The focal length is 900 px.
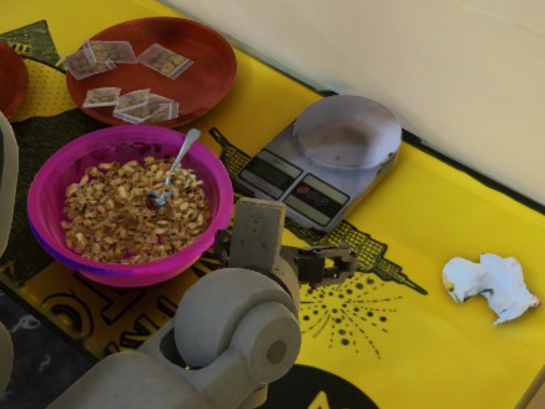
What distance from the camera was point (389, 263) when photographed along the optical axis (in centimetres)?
112.6

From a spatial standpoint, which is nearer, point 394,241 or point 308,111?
point 394,241

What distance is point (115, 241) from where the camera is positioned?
3.698 feet

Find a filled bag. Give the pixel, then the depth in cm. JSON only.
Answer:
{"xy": [100, 49], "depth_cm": 137.1}

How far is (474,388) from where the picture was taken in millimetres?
1006

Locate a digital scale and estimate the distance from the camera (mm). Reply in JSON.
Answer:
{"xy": [339, 134], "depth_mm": 1238}

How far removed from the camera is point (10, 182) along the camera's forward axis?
60.9 centimetres

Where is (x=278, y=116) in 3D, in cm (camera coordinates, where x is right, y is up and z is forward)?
(0.9, 12.8, 130.8)

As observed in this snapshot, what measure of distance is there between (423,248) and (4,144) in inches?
25.96

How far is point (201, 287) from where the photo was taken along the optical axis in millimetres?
692

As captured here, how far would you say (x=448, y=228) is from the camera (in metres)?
1.16

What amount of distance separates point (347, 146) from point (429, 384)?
36.0 centimetres

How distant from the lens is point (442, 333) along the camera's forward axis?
105.6 cm

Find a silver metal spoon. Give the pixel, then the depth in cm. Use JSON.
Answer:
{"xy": [152, 197], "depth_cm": 114.5}

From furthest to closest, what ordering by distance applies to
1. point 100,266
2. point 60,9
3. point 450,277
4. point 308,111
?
1. point 60,9
2. point 308,111
3. point 450,277
4. point 100,266

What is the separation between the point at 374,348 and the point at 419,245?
16.7 cm

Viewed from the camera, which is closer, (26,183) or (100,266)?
(100,266)

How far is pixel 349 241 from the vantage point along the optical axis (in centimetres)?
115.2

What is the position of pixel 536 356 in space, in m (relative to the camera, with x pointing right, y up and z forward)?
(0.305, -0.175, 1.032)

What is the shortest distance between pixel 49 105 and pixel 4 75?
10.2cm

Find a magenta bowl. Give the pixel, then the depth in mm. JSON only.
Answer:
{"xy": [106, 149], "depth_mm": 1185}
